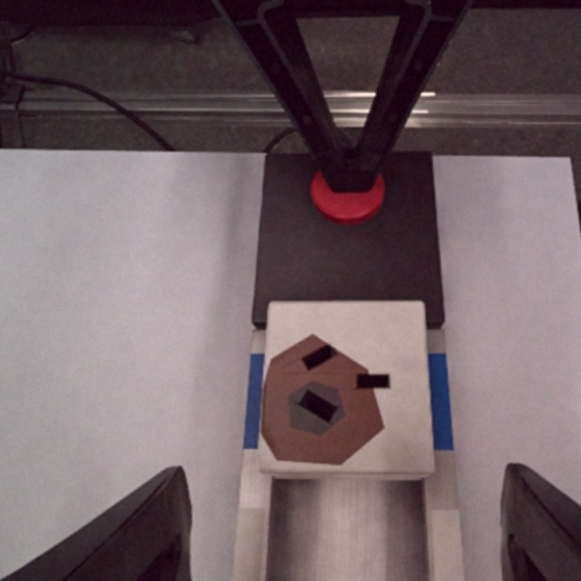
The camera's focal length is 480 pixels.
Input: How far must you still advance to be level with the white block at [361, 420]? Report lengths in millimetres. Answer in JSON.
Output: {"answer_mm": 29}
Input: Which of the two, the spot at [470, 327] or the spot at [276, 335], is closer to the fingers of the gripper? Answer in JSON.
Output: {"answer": "spot at [276, 335]"}
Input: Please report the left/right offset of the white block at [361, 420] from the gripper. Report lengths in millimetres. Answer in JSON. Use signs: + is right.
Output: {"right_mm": 5}
